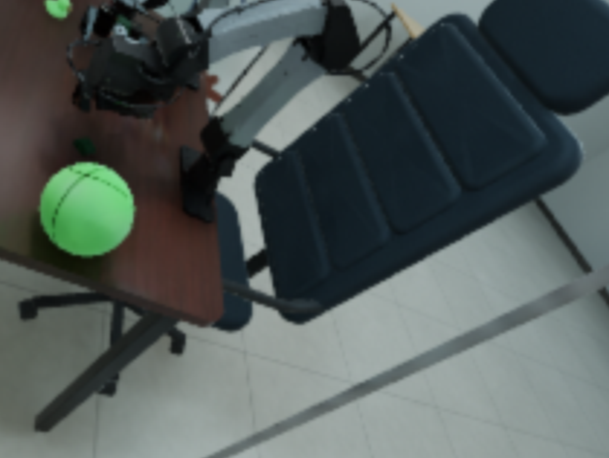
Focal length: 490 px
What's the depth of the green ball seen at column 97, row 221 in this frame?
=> approximately 60.7 cm
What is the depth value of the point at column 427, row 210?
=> approximately 110.1 cm
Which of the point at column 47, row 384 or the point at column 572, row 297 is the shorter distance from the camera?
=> the point at column 572, row 297
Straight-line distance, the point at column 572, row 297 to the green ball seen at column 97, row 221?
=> approximately 61.3 cm
